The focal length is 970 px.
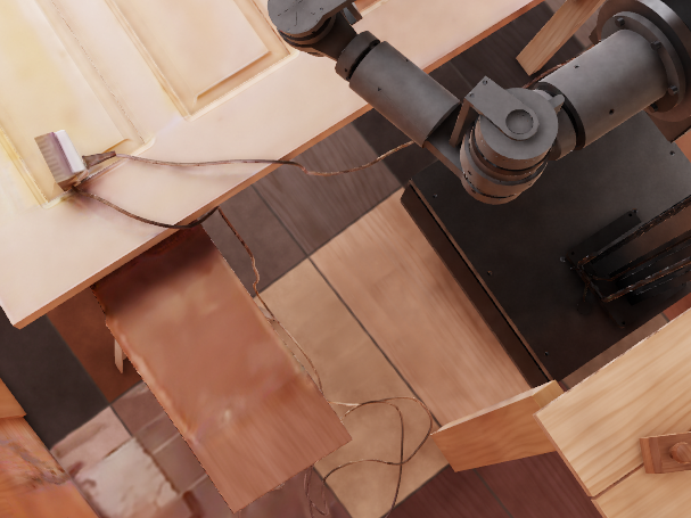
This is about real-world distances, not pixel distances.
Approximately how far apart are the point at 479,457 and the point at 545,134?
3.929 feet

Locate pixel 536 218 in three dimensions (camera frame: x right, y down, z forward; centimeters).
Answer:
(39.7, -8.5, 207.4)

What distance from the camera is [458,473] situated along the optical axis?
93.11 inches

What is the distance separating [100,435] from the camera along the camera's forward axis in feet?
7.600

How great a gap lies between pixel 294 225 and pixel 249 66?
91.9cm

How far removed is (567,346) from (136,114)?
1.012m

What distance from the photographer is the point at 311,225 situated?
8.068ft

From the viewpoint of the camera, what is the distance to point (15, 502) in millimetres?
1930

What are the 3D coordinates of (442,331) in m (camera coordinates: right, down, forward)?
(0.237, 0.180, 2.430)

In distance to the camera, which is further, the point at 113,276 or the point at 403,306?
the point at 403,306

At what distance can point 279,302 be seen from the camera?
2.414 meters

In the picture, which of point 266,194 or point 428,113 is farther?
point 266,194

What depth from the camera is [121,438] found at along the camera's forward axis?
231.9cm

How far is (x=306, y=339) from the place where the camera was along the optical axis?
240.1 cm

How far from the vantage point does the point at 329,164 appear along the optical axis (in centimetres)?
249.5

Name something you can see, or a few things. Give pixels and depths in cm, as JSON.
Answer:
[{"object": "brown wooden board", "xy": [219, 343], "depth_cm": 149.9}]

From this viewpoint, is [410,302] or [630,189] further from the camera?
[410,302]

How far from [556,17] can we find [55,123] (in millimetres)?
1334
